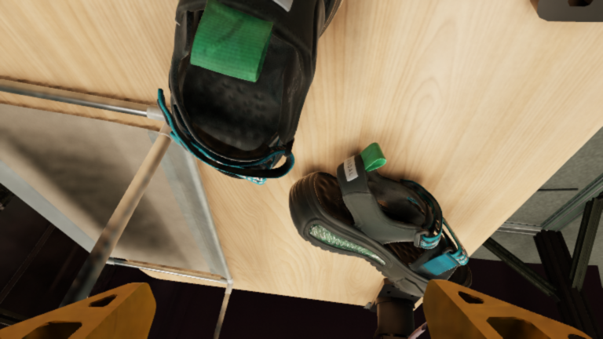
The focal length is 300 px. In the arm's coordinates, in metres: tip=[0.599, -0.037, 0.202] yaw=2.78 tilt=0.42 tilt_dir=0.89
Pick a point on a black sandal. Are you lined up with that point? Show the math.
Black sandal: pixel (313, 205)
Spot straight below the gripper: (327, 56)
Offset right in the picture ≈ 0.001 m
Offset up in the picture ≈ -0.102 m
Picture right, in the arm's axes = (cos(yaw), sin(yaw)) = (cos(2.78), sin(2.78)) = (-0.935, 0.354)
Picture up, in the arm's axes = (-sin(yaw), cos(yaw)) = (-0.354, -0.935)
Move = offset right × picture right + offset up × picture up = 0.001 × (-0.935, 0.354) + (-0.102) × (-0.354, -0.935) = (0.035, 0.096) m
Goal = tip + move = (0.599, -0.037) + (0.035, 0.096) = (0.634, 0.059) m
Length of the move = √(0.035² + 0.096²) = 0.102 m
Lined up (within 0.02 m)? 0.102 ≥ 0.02, so no
